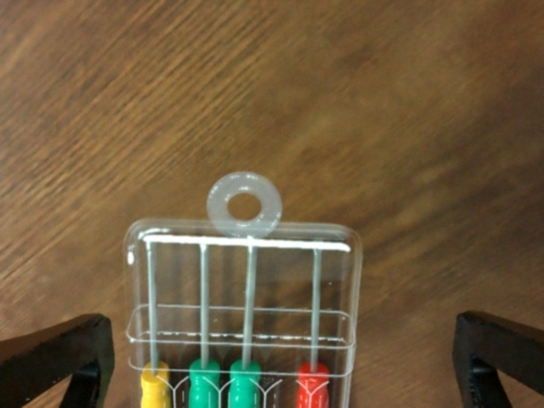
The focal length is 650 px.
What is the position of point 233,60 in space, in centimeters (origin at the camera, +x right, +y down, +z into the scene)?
(-1.1, -3.9, 17.9)

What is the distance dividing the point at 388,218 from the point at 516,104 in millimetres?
49

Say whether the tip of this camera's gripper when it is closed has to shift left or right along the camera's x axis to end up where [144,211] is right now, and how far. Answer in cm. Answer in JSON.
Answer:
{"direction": "left", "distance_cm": 4.2}

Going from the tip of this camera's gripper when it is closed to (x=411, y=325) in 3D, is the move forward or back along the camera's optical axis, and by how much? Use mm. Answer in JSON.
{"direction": "forward", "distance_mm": 42}

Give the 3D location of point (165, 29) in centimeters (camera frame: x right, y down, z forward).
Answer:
(-2.9, -4.7, 17.5)

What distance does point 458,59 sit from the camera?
178 mm

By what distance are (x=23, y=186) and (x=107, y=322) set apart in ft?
0.180

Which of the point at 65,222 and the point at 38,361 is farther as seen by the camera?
the point at 65,222

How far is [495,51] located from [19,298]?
16.6 centimetres

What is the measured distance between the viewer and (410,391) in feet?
0.759

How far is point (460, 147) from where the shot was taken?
19.0 centimetres

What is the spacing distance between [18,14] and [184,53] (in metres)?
0.045

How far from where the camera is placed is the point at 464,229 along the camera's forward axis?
202 millimetres

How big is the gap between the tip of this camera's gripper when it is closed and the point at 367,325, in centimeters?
5.2

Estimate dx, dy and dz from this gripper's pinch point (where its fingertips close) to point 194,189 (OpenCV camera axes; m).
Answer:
(-0.027, -0.039, 0.020)

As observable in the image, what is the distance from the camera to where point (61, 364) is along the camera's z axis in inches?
5.40

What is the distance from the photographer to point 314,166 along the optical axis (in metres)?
0.193

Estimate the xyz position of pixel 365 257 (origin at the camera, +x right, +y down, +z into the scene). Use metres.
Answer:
(0.030, 0.017, 0.207)

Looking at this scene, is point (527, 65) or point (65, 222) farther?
point (65, 222)

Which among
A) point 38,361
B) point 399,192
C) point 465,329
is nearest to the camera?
point 38,361

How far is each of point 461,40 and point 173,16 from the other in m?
0.078

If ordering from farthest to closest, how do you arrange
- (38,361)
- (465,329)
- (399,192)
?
(399,192)
(465,329)
(38,361)

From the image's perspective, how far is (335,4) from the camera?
0.172 meters

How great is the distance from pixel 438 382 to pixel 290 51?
128 millimetres

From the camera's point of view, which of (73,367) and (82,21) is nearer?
(73,367)

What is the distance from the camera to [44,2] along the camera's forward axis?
0.565 feet

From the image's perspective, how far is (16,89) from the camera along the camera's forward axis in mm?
183
